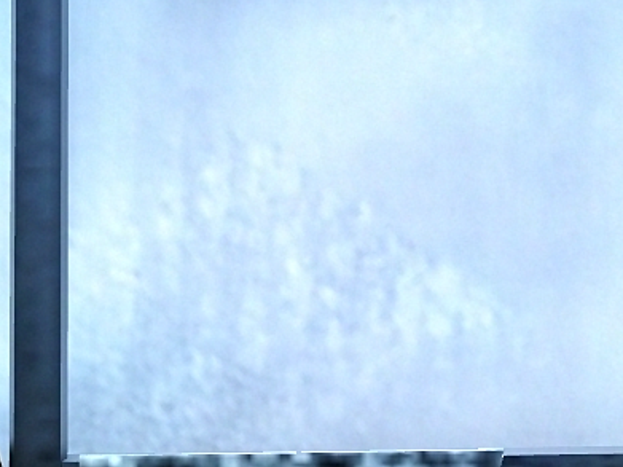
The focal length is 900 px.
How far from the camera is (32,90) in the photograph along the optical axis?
9.4cm

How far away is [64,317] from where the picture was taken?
0.094 meters

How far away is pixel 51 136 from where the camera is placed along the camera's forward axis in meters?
0.094

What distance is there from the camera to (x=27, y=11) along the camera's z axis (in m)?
0.095

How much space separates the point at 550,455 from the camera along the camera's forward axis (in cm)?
9.0
